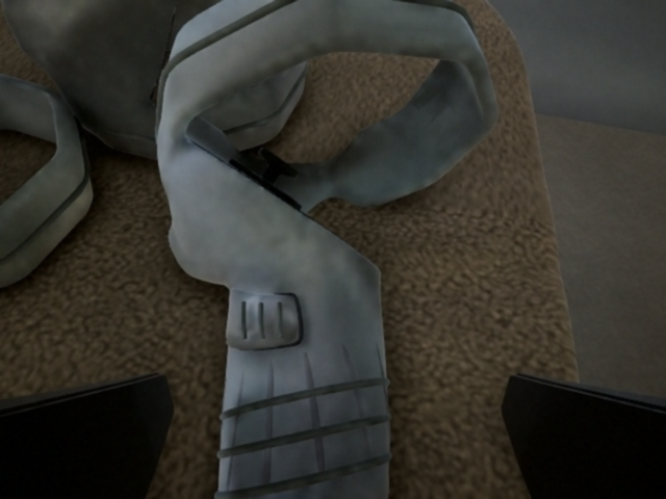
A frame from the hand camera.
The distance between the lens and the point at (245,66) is 0.107 m.
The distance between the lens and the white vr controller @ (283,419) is 0.109 m.
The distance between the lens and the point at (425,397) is 0.145 m.
